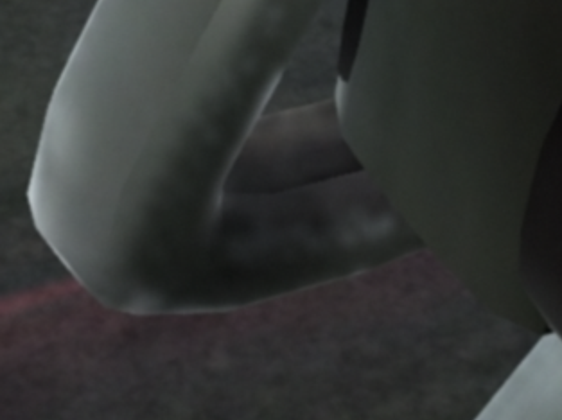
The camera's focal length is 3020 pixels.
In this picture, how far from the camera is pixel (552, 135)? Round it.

0.28 m.

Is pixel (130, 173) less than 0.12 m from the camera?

No.

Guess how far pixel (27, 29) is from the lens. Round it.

1.01 m.

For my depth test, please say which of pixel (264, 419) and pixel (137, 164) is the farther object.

Pixel (264, 419).

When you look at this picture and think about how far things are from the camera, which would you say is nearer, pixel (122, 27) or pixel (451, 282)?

Pixel (122, 27).

